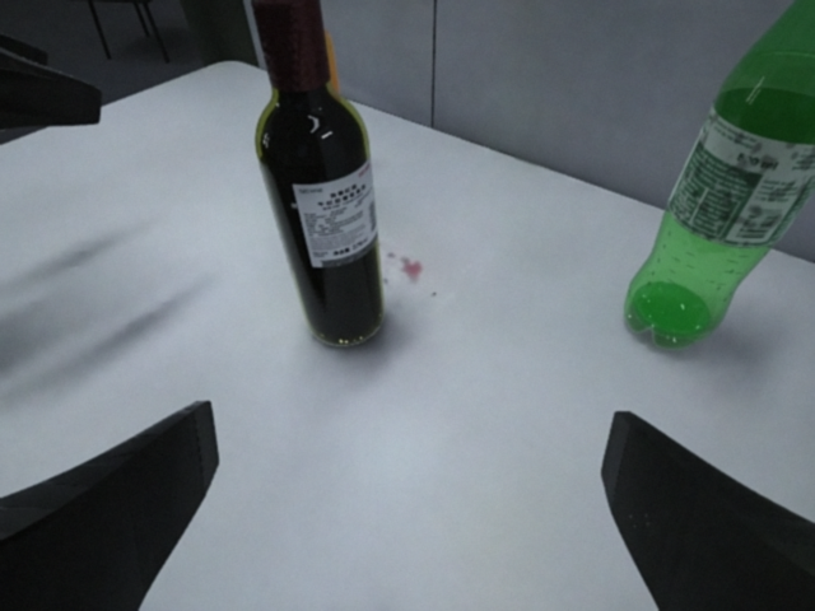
### whats the distance to the dark wine bottle at column 301, row 181 from the gripper fingers
Round it.
16 centimetres

### Tell me if the green soda bottle at column 768, row 112 is further right than the fingers. True or false?
true

### Is point column 344, row 573 right of the gripper or left of it?
left

### Advance the TCP 6 centimetres along its approach direction: would it remain short of the green soda bottle at column 768, row 112? True or false?
true

### How far do I need to slide sideways to line up with point column 563, row 186? Round it.
right by 14 centimetres

